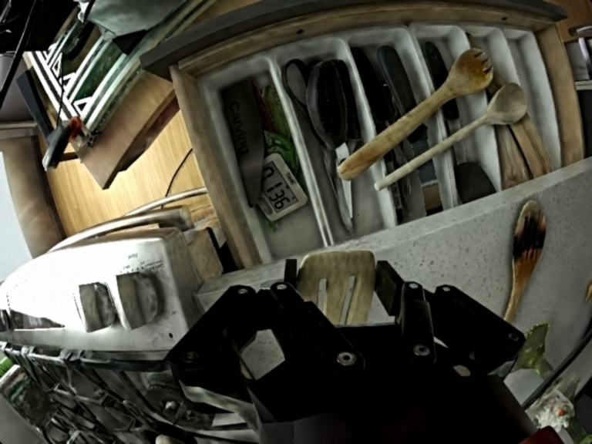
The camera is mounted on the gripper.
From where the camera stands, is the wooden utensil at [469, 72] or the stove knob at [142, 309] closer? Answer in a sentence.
It looks like the stove knob is nearer.
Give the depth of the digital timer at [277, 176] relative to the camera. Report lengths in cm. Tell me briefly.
Estimated at 32.5 cm.
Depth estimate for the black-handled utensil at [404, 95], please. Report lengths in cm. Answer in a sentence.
It's about 26.8 cm away.
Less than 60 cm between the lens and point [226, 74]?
yes
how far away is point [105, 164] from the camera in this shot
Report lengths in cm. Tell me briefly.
Looks like 35.0 cm.
